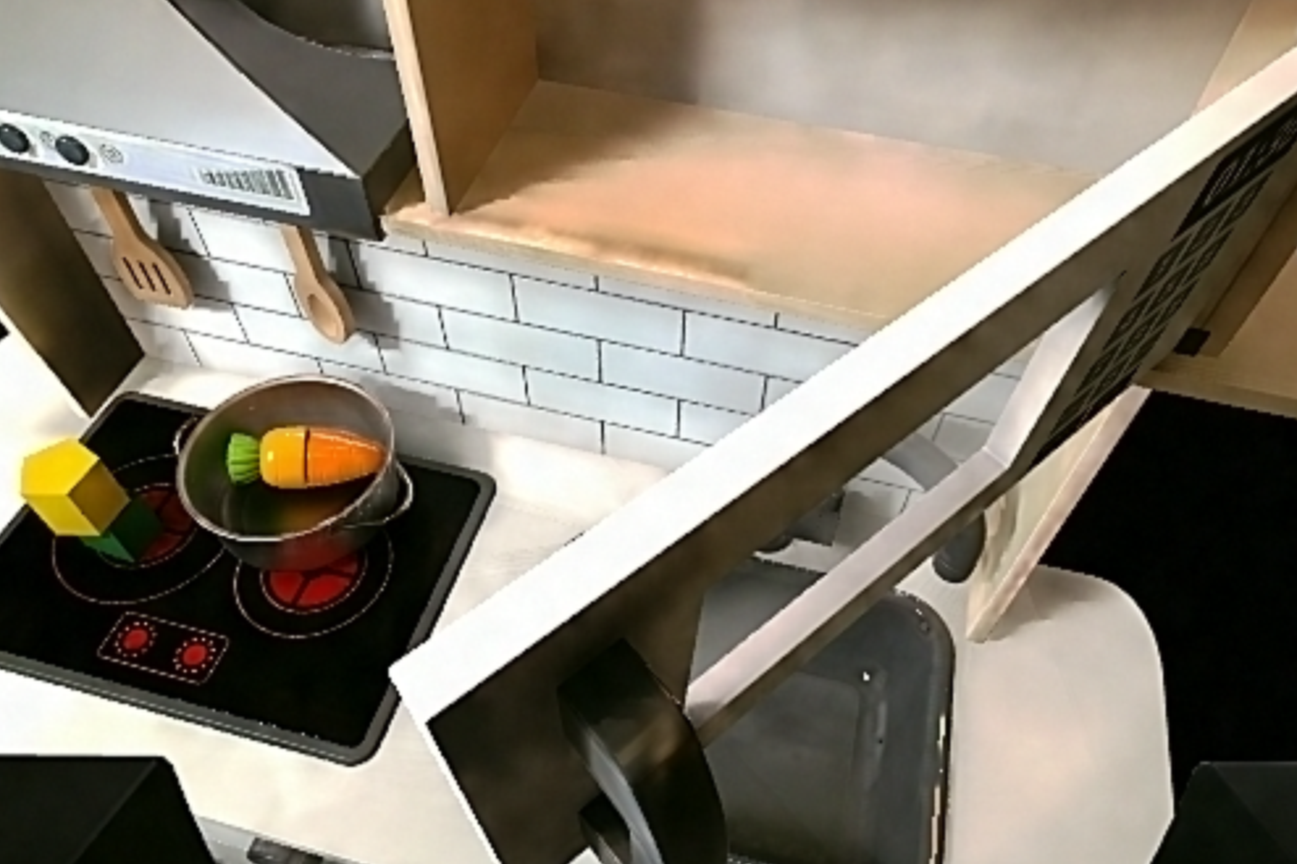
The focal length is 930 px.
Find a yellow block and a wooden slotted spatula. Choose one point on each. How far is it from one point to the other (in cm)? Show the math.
Yellow block: pixel (93, 500), depth ≈ 50.8 cm
Wooden slotted spatula: pixel (148, 282), depth ≈ 55.9 cm
Gap in the image plane ≈ 12.7 cm
Depth gap = 55.9 − 50.8 = 5.1 cm
Total distance = √(gap in the image plane² + depth gap²) = √(12.7² + 5.1²) = 13.7 cm
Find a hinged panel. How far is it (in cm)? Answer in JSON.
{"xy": [539, 715], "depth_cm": 13.8}
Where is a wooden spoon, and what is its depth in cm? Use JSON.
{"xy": [334, 308], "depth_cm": 52.5}
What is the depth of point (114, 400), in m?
0.632
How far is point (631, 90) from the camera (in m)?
0.410
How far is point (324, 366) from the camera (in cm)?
61.9
